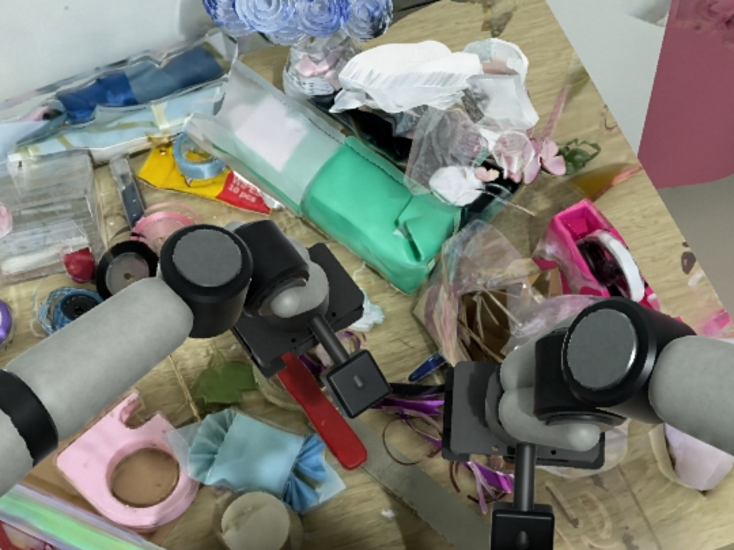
**Question:** What is the distance between the camera and the red utility knife at pixel (345, 440)?
**Answer:** 1.11 metres.

**Question:** If I drew a straight line from the green white wrapped roll at pixel (320, 181) to pixel (243, 534), how long would it be?
**Answer:** Straight line: 0.36 metres.

**Question:** Would you say the grey ruler at pixel (377, 465) sits under 0.8 metres away from the camera?
**Answer:** No

